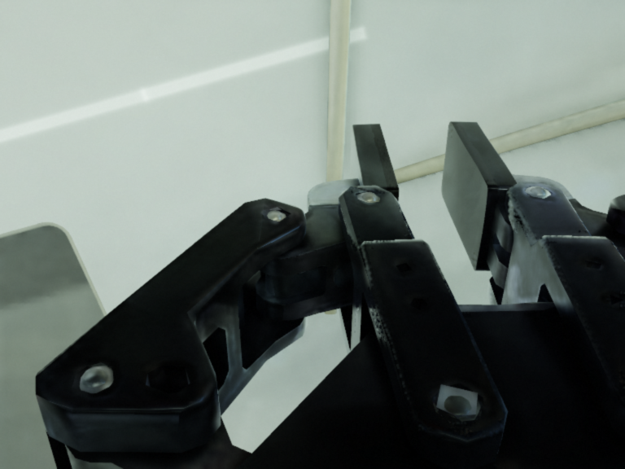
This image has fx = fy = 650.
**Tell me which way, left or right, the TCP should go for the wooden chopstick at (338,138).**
The wooden chopstick at (338,138) is positioned to the gripper's left.

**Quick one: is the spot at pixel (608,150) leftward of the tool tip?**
no

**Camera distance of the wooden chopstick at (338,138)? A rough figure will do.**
The image puts the wooden chopstick at (338,138) at a depth of 23 centimetres.

